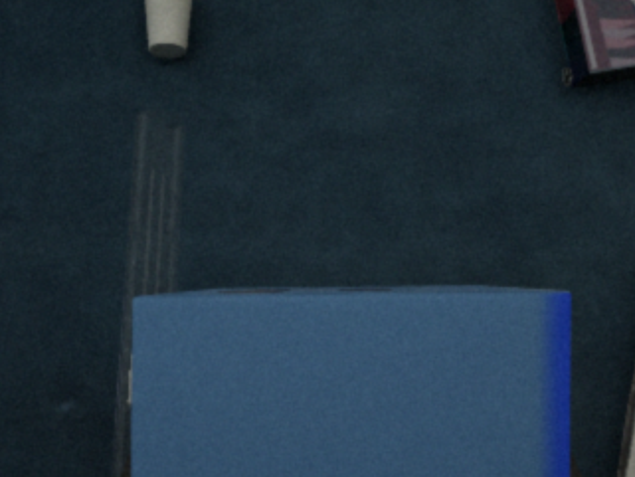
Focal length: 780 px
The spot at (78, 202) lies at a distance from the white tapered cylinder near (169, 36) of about 7.7 cm.
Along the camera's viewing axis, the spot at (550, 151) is 31.8 cm out.
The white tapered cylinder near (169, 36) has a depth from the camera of 32.1 cm.
